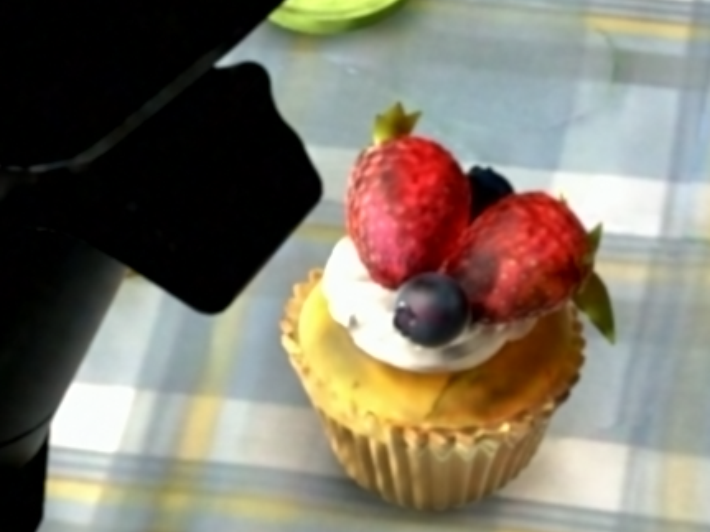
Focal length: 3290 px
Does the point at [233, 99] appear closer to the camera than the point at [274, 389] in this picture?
yes
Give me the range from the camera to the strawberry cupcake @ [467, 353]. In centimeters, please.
67.2
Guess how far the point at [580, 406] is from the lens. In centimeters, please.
72.8
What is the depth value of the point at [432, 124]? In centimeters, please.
80.1
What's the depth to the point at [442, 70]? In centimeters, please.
81.7
